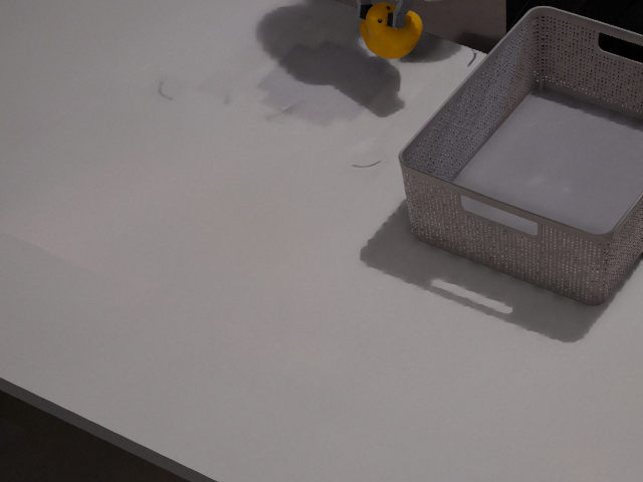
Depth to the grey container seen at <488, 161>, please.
Approximately 2.93 meters

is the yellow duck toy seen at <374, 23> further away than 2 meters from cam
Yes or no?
Yes

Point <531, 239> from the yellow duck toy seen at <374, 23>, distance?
Approximately 0.42 meters

